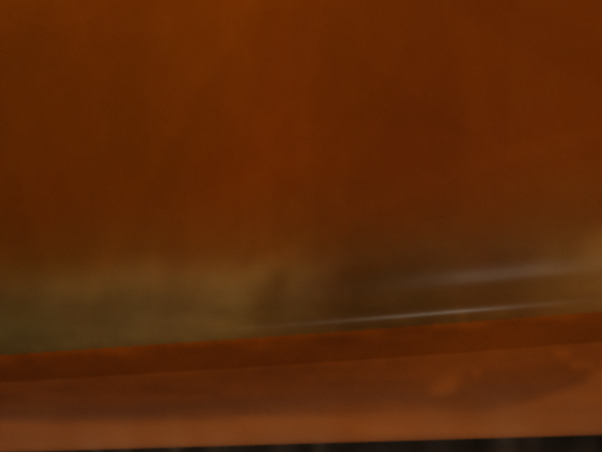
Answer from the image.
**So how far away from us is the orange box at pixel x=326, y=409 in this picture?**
20.6 cm

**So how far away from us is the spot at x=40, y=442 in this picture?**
30.2 cm

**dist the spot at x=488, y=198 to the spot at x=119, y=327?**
7.7 cm

